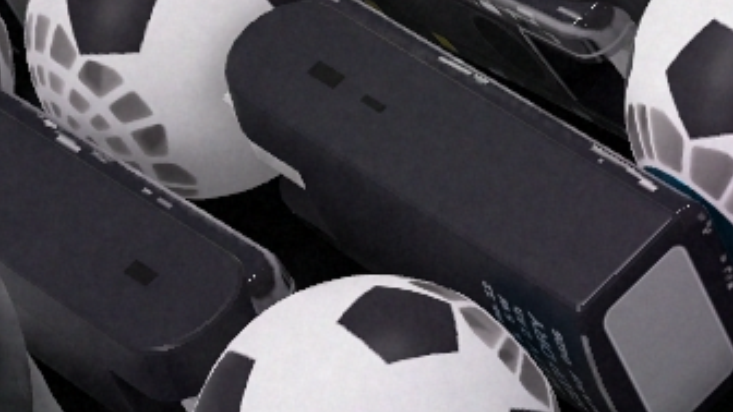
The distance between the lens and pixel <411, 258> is 74.3 centimeters.
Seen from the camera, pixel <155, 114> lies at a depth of 78.5 centimeters.
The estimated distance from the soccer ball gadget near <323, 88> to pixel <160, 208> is 3.7 centimeters.
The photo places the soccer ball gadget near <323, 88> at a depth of 75.6 centimeters.
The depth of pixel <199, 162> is 79.3 centimeters.
